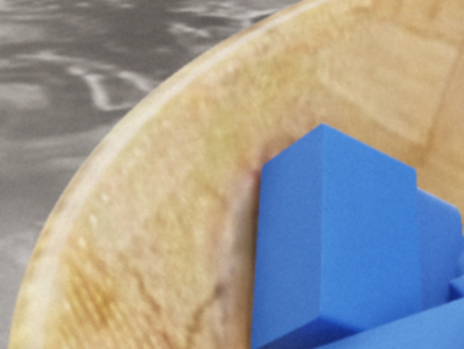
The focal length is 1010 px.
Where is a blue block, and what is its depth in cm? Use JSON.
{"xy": [314, 258], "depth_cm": 27.7}
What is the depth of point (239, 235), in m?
0.311
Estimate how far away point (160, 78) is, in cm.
54.3
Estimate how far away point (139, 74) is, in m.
0.553
